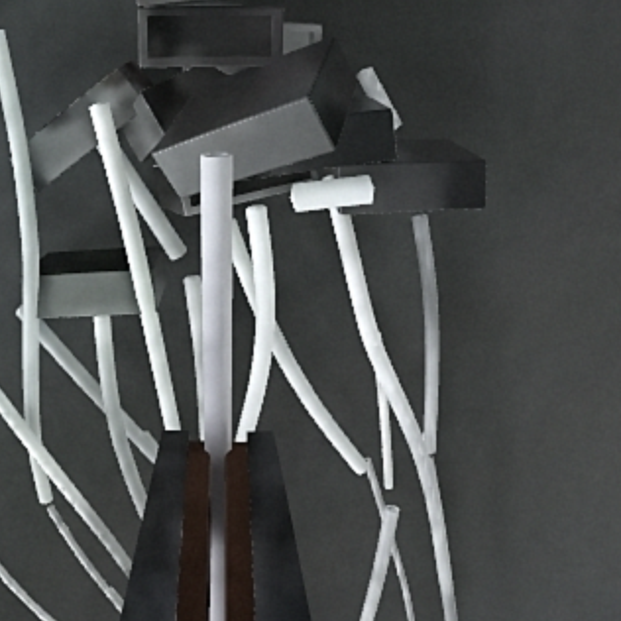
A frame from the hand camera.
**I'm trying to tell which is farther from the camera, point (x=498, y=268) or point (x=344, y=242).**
point (x=498, y=268)

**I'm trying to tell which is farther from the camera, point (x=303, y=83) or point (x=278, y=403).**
point (x=278, y=403)

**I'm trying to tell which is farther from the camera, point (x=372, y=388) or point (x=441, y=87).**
point (x=372, y=388)

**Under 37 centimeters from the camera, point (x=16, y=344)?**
Yes.

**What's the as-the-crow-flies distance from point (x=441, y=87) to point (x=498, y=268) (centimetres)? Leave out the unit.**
5.1

